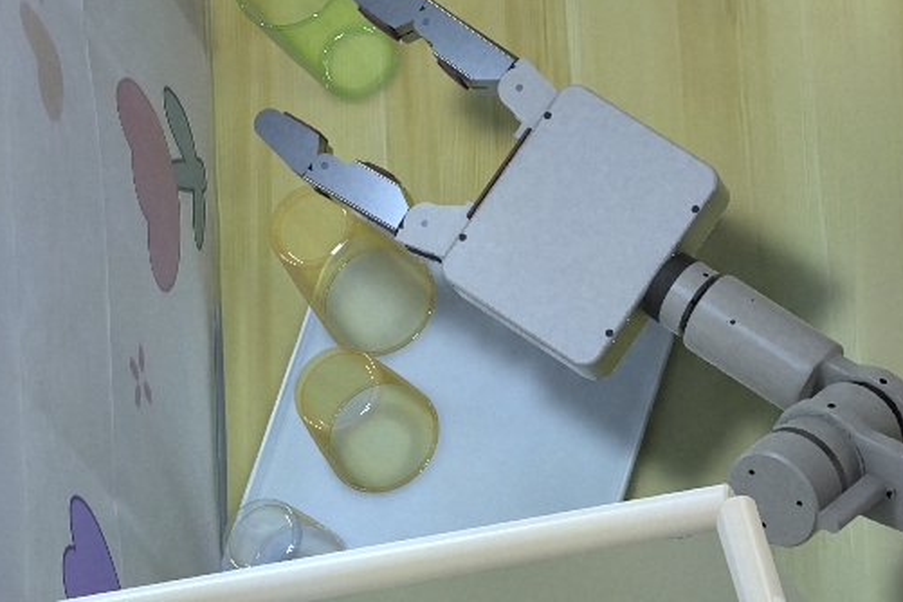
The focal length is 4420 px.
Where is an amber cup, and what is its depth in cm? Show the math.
Pixel: (334, 397)
Endpoints: (318, 448), (412, 385)
Size in the image = √((412 - 318)² + (448 - 385)²) = 113 px
Physical size ≈ 7.8 cm
Depth = focal length · physical size / size in the image = 4420 · 7.8 / 113 = 305.1 cm
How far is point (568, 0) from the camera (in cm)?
310.5
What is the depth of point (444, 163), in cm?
308.7
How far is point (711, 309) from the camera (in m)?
2.770
